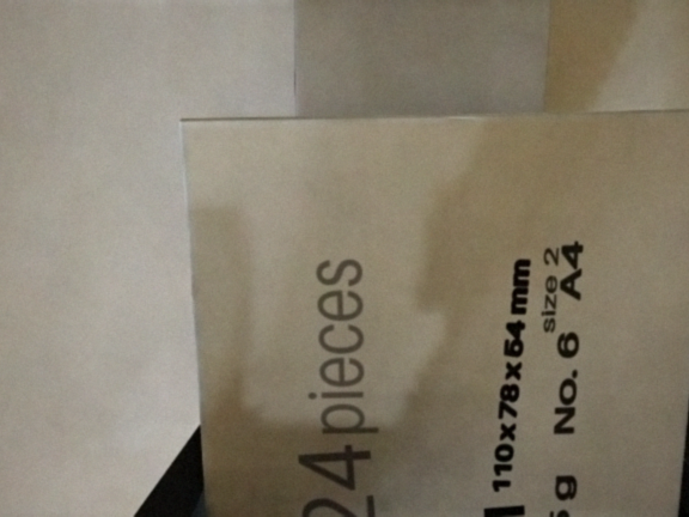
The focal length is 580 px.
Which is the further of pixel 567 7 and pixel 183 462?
pixel 567 7

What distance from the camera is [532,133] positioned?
0.08 metres

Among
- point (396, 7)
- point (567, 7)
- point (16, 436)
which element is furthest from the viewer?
point (16, 436)

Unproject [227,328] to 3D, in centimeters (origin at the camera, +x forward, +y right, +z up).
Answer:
(8.9, -1.8, -1.1)

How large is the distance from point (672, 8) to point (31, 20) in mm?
298

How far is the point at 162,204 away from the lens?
28.3cm

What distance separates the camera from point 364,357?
8.9cm

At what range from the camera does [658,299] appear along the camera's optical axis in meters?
0.09

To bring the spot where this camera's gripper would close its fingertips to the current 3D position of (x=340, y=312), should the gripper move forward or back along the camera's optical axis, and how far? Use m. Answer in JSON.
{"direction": "back", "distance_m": 0.029}

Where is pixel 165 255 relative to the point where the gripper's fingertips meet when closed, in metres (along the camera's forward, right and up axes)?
(0.171, -0.103, 0.037)

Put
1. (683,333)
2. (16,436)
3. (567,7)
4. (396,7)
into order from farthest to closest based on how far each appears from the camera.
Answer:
(16,436) > (567,7) > (396,7) > (683,333)

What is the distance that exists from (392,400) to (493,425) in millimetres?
16

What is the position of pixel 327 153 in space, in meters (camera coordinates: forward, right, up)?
(0.084, -0.002, 0.015)

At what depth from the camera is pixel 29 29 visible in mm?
271

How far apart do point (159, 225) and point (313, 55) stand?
0.15 metres

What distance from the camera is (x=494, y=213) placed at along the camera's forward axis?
0.08 meters

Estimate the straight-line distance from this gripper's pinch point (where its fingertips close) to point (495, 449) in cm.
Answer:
2.8

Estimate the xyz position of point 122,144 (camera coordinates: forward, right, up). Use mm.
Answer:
(279, -106, 55)

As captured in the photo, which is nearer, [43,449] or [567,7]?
[567,7]

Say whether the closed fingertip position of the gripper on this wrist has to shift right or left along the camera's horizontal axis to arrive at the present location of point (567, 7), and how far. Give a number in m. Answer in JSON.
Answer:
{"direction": "right", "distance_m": 0.089}

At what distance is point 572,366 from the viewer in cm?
8.8

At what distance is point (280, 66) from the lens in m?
0.27

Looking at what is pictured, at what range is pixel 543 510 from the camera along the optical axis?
9.3 centimetres

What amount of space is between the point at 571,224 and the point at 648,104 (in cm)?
22.9

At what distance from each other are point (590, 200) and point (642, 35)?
0.23 metres
